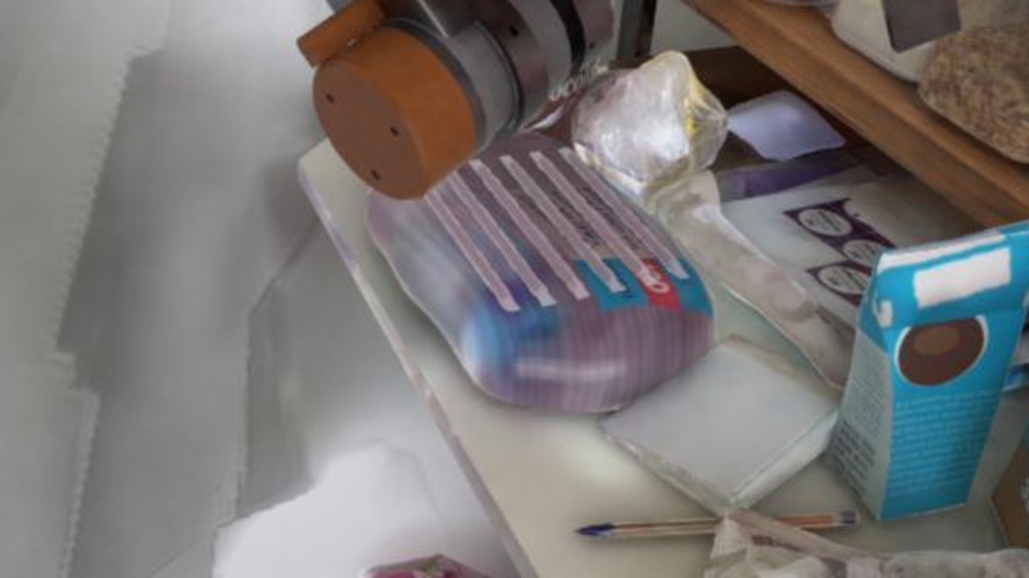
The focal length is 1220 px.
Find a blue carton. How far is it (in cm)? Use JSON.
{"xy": [910, 441], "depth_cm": 61.5}
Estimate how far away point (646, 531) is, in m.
0.606
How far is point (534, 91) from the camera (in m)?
0.470
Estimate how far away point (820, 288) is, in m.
0.722
